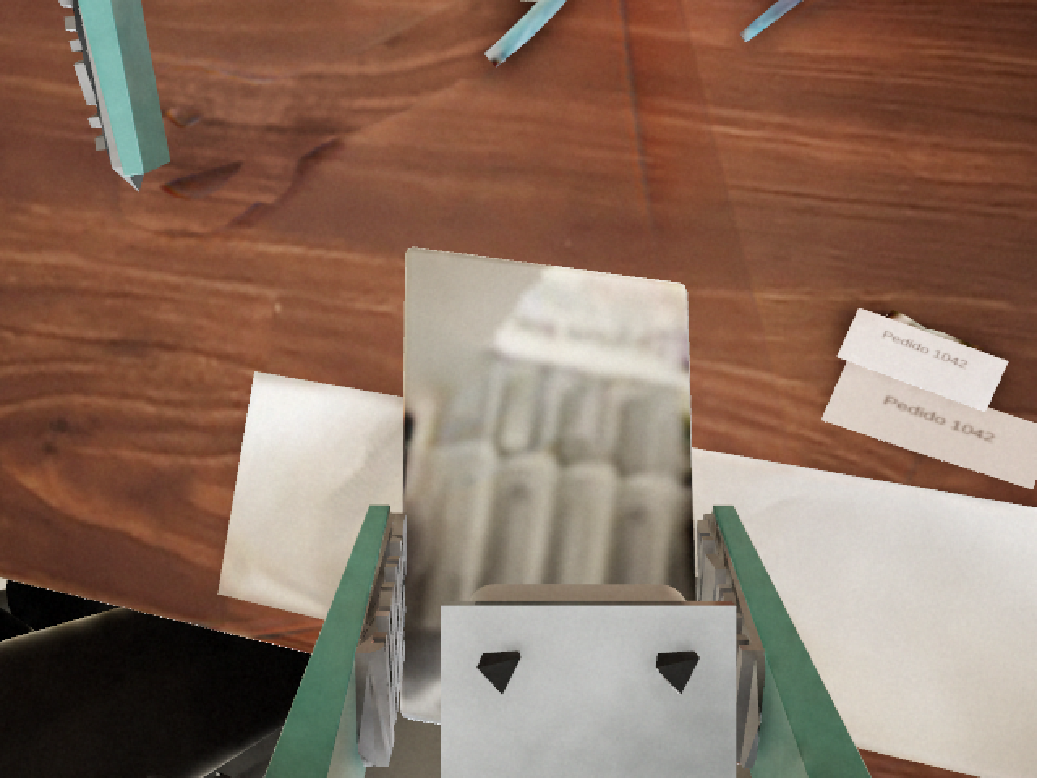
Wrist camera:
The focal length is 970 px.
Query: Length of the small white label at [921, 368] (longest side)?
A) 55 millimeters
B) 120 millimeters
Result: A
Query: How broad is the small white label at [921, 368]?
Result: 20 millimeters.
